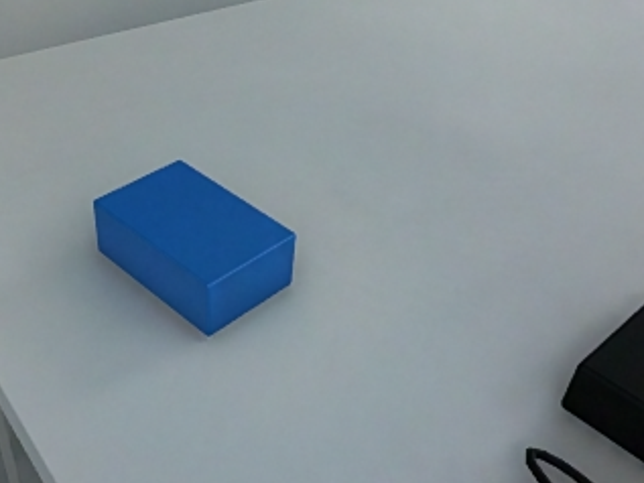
* **distance camera to the blue box at (159,226) (millimetres):** 408
* **nearer the camera, point (563,362) or point (508,45):** point (563,362)
* **viewer distance to point (287,295) (millimetres):** 431
* **point (15,439)/point (620,177) farther from lens:** point (15,439)
* **camera-to-point (338,374) distance (millimetres):** 391
* **sensor-to-point (210,439) distance (millimetres):** 353
